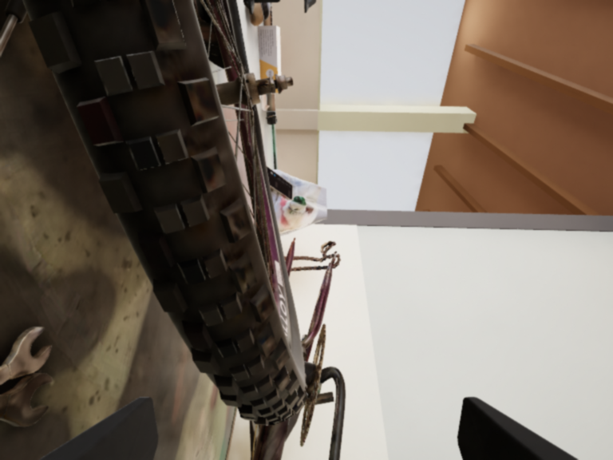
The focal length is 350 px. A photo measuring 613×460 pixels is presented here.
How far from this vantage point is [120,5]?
0.274ft

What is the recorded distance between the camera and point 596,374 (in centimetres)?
124.1

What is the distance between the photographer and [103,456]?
0.064 metres

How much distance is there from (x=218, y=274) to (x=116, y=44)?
69 millimetres

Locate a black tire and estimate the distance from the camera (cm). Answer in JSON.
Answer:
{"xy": [185, 251], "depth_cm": 11.0}

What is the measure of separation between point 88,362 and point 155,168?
0.996 ft

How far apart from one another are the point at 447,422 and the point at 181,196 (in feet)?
4.180

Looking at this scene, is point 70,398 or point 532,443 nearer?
point 532,443

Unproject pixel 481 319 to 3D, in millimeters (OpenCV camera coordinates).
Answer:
(718, 365, 1435)

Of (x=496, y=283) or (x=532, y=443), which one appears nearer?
(x=532, y=443)

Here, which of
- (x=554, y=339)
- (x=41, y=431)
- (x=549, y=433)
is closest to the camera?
(x=41, y=431)

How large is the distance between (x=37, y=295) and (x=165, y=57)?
249 millimetres

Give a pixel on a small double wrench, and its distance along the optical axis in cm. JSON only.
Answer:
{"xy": [16, 361], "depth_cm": 22.7}

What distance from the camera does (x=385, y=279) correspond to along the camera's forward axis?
1618 mm

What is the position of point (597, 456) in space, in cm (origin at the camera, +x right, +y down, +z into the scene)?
(85.7, 66.6, 103.1)

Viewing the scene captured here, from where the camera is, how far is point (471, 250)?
1.787 meters

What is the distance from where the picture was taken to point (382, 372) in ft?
4.076

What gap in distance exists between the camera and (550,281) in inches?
63.40

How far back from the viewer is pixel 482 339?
1354 mm
